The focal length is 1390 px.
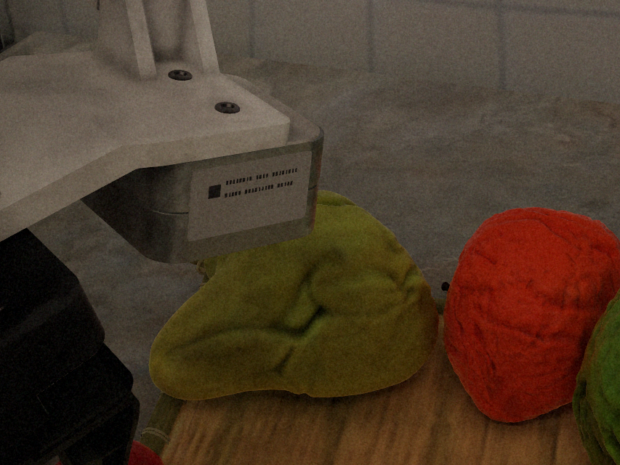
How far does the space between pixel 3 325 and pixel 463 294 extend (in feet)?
0.700

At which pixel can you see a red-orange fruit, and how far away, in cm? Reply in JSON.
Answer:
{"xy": [537, 335], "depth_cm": 42.1}

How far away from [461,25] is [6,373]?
0.501 meters

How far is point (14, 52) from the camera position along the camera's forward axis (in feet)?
2.606

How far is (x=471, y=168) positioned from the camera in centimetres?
61.7

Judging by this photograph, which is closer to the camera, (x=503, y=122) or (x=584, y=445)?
(x=584, y=445)

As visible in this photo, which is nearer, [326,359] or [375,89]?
[326,359]

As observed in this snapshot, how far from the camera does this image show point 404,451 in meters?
0.445

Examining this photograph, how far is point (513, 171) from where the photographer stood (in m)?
0.611

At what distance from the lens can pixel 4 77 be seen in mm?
294

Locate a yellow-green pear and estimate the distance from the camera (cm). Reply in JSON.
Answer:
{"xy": [355, 293], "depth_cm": 43.8}

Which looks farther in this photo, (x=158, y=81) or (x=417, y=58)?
(x=417, y=58)

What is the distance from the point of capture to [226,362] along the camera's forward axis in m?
0.437

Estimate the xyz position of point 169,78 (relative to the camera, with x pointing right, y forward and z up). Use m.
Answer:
(-0.030, 0.299, 0.033)

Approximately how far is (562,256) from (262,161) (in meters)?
0.167

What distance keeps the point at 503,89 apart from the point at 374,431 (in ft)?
1.003

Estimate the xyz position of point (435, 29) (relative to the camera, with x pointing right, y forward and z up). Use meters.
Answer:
(0.064, 0.717, 0.104)

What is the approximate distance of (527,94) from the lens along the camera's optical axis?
0.676 meters

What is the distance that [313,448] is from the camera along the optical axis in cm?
44.9
